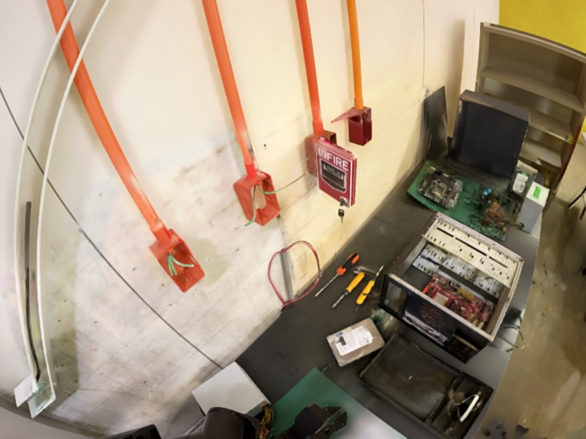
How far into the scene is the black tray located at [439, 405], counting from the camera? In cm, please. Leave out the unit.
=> 50.4
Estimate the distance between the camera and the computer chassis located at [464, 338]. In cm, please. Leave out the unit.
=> 53.9
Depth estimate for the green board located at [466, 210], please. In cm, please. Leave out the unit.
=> 99.3
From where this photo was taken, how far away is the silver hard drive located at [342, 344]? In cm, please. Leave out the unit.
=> 69.8
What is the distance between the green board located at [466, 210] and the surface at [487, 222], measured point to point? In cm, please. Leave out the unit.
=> 11.1
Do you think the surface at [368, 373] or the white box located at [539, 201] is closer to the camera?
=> surface at [368, 373]
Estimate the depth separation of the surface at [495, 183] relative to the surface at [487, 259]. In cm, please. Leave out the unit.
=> 43.6
